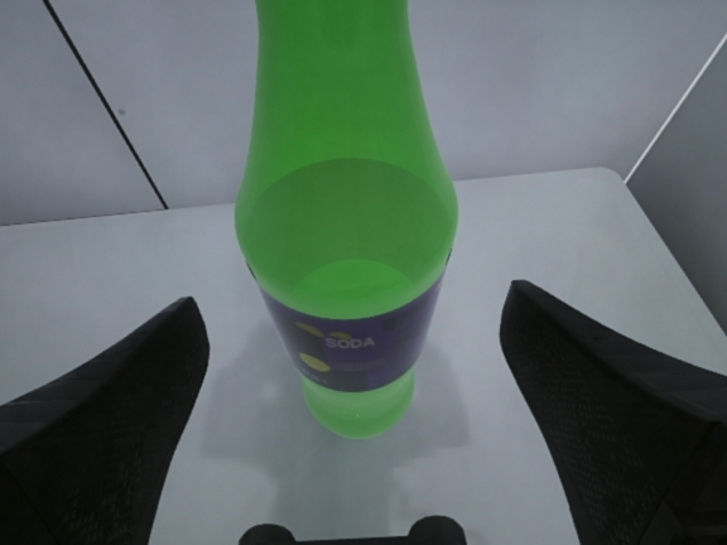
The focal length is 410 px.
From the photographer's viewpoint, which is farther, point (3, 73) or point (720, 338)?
point (720, 338)

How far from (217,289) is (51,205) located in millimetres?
155

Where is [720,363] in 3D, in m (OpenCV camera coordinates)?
(0.224, 0.058, 0.261)

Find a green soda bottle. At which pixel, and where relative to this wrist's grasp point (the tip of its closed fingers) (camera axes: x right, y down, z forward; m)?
[321,165], offset (-0.006, -0.034, -0.045)

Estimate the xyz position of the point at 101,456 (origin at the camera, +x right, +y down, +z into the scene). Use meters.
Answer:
(-0.047, 0.033, 0.075)

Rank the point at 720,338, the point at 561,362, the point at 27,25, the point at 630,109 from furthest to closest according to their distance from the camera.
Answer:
the point at 630,109
the point at 720,338
the point at 27,25
the point at 561,362

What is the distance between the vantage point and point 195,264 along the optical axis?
30.9 cm

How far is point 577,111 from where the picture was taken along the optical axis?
0.310 m

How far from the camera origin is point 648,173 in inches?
14.04

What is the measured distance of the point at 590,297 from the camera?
289 millimetres

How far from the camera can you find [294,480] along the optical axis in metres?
0.228

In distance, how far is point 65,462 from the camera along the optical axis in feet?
0.215

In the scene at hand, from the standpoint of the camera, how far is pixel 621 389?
7.2 centimetres

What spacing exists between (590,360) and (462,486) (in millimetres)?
174

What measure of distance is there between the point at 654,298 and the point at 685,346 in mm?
36

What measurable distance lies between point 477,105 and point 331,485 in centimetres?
26.4

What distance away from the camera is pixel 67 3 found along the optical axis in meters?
0.215

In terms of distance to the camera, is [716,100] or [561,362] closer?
[561,362]
